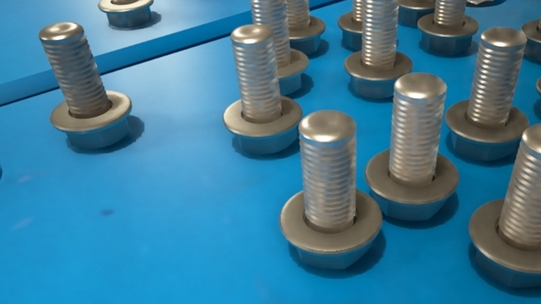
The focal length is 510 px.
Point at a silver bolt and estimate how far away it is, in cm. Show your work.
Position in the image: (263, 71)
Opposite edges: (251, 24), (262, 123)
Size in the image = sqrt((262 - 251)**2 + (123 - 24)**2) = 100 px
Real size ~ 3.7 cm
Depth = focal length * real size / size in the image = 510 * 3.7 / 100 = 18.9 cm
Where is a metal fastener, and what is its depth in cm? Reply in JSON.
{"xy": [321, 243], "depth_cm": 15.3}
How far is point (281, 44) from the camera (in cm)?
23.4
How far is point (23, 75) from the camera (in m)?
0.267
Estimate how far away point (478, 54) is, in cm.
18.6
